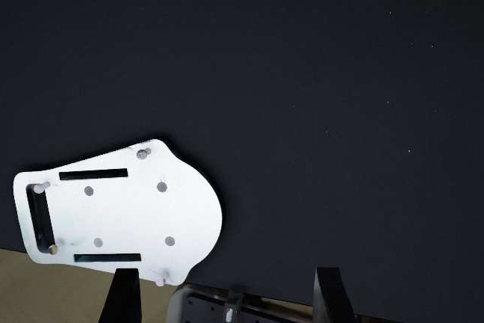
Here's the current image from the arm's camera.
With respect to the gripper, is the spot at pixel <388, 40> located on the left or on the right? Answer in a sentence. To reach the spot at pixel <388, 40>, the hand has to go right.
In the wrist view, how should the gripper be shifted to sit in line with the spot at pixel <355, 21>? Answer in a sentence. Pointing the fingers straight at the spot at pixel <355, 21> calls for a shift of 0.136 metres right and 0.039 metres up.
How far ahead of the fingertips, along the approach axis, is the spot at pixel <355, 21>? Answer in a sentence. Projected onto the approach axis, the distance from the fingertips to the spot at pixel <355, 21> comes to 0.426 metres.
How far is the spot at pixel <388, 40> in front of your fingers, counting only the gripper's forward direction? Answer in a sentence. Counting only the direction the gripper points, the spot at pixel <388, 40> is ahead of the jaw tips by 0.416 metres.
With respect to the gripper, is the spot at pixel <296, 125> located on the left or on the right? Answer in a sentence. Measured against the claw, the spot at pixel <296, 125> lies right.
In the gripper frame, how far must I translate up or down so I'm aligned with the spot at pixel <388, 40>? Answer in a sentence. According to the wrist camera, the spot at pixel <388, 40> sits relative to the claw's center line at 0.021 metres up.
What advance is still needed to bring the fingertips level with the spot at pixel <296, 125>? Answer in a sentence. Only counting the approach direction, the spot at pixel <296, 125> is forward of the fingertip plane by 0.425 metres.
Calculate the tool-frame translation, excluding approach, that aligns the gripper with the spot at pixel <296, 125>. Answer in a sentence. In gripper coordinates, pointing the fingers straight at the spot at pixel <296, 125> calls for a shift of 0.079 metres right and 0.077 metres down.
